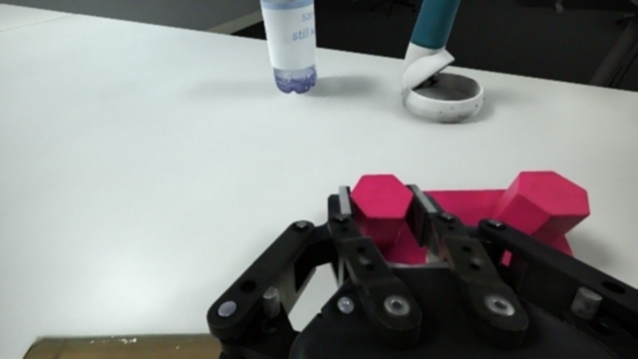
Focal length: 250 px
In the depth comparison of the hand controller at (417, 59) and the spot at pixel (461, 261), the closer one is the spot at pixel (461, 261).
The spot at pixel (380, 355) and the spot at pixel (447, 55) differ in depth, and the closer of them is the spot at pixel (380, 355).
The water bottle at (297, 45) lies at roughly 306 millimeters from the camera.
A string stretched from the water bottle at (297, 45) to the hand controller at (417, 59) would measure 142 millimeters.
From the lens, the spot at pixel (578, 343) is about 64 millimeters away.
